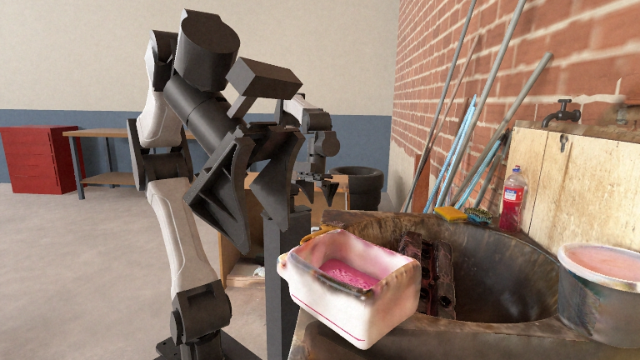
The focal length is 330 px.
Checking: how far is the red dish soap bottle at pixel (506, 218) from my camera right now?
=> ~110.1 centimeters.
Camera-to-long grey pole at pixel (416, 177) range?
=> ~169.4 centimeters.
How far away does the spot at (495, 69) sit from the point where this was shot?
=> ~118.3 centimeters.
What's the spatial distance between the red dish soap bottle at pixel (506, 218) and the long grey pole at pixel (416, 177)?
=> ~62.5 centimeters.
